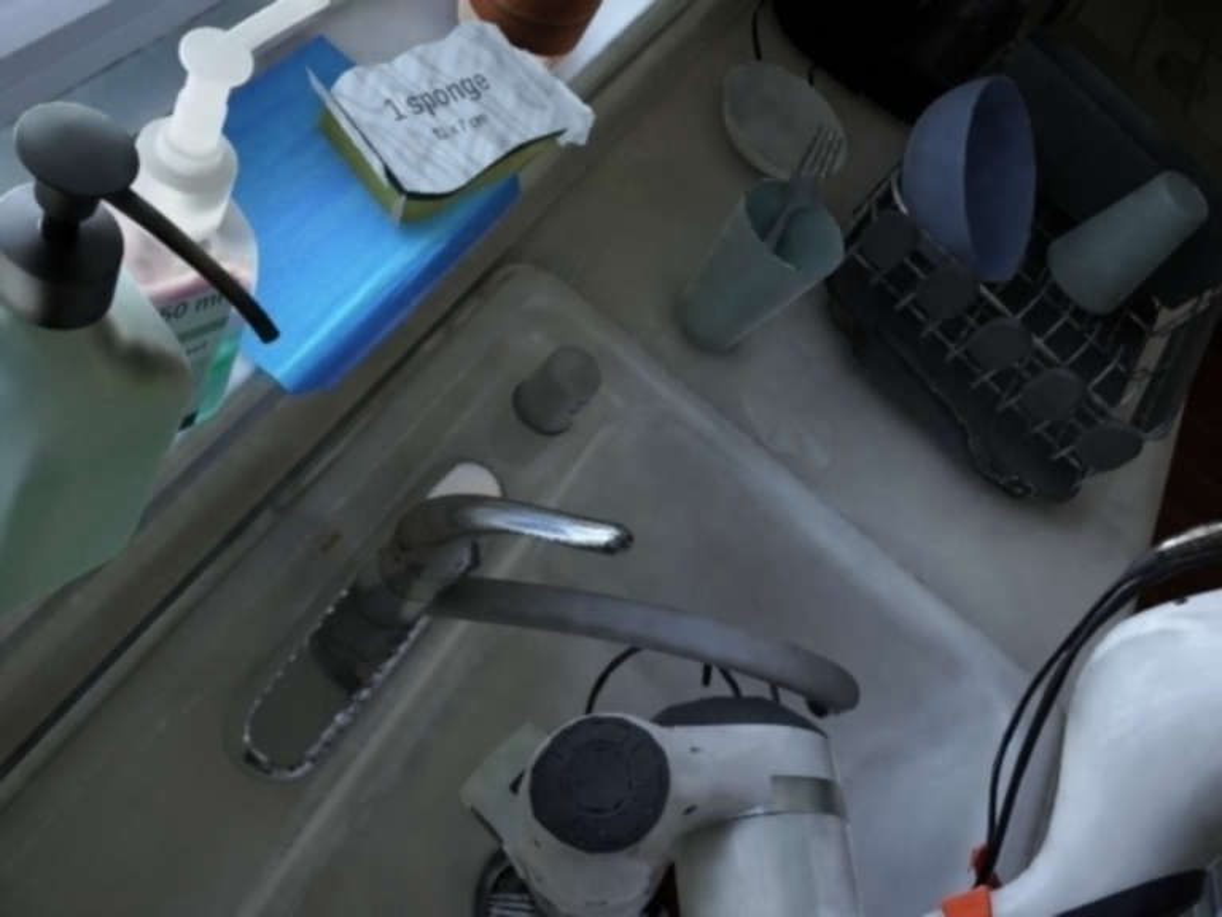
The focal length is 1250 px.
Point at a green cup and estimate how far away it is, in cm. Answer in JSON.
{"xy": [737, 290], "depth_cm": 94.1}
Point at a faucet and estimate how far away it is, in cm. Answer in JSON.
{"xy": [258, 729], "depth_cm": 67.4}
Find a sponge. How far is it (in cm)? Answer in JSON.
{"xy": [411, 158], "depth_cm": 55.6}
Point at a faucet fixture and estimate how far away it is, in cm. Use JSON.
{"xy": [444, 521], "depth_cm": 65.3}
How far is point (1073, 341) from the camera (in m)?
1.222
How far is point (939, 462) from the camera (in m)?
1.077
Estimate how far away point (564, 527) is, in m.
0.635
